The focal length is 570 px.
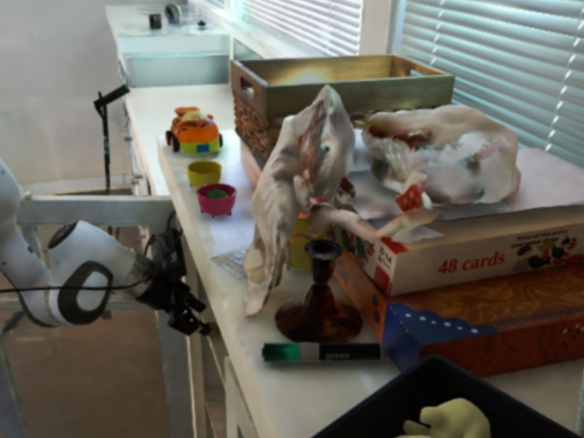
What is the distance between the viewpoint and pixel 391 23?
1.13 m

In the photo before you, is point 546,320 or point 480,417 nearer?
point 480,417

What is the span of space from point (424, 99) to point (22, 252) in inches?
28.64

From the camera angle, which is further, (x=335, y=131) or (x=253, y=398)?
(x=335, y=131)

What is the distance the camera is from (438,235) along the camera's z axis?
22.04 inches

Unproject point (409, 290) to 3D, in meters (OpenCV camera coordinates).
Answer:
(0.118, 0.072, 0.560)

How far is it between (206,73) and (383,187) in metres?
1.99

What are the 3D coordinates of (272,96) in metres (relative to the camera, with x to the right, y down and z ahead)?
(-0.027, -0.168, 0.791)

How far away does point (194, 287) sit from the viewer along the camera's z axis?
1277 millimetres

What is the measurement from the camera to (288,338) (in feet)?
1.89

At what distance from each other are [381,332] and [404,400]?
11.7 cm

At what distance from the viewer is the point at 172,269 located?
39.99 inches

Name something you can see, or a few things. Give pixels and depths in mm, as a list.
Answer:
- lumpy rounded mass (446, 156): 548 mm

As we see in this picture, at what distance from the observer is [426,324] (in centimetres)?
51.6

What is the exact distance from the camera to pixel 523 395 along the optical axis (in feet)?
1.67

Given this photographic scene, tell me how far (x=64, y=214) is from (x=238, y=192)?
0.44 metres

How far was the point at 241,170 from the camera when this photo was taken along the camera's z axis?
101.0 cm

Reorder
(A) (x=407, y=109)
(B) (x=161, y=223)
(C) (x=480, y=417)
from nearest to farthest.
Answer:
(C) (x=480, y=417) < (A) (x=407, y=109) < (B) (x=161, y=223)
